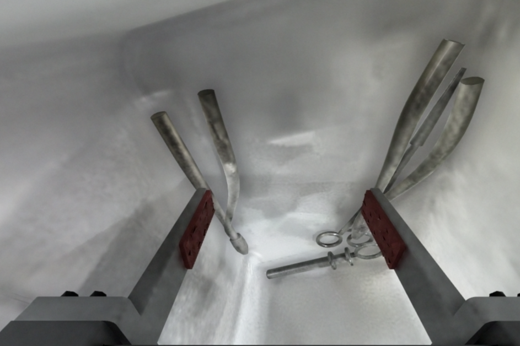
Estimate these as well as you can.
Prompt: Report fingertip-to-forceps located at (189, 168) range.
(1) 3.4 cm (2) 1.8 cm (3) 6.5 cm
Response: 3

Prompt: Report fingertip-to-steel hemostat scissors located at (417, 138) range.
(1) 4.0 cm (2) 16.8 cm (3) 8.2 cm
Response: 3

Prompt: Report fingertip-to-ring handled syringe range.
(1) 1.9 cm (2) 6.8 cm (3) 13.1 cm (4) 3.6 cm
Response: 3

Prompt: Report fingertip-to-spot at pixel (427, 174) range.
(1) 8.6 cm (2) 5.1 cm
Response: 1

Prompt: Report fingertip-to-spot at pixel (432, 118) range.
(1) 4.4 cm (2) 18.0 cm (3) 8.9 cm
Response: 3

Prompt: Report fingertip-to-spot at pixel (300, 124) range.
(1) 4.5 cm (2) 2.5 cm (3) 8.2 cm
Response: 1

